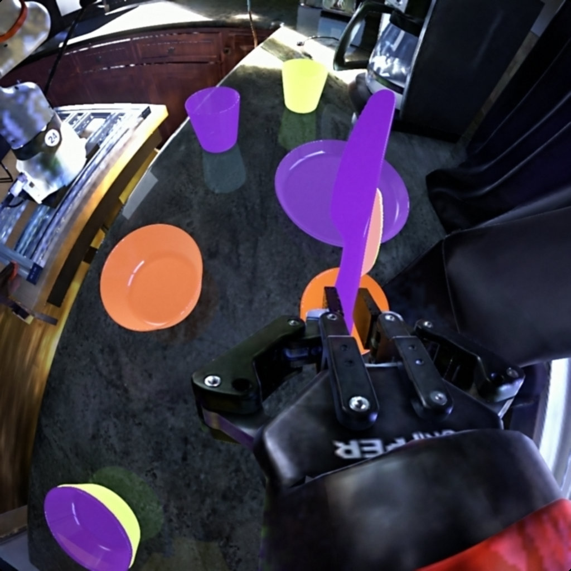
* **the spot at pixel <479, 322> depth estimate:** 236 mm
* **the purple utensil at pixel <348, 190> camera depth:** 130 mm
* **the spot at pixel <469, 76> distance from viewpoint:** 287 mm
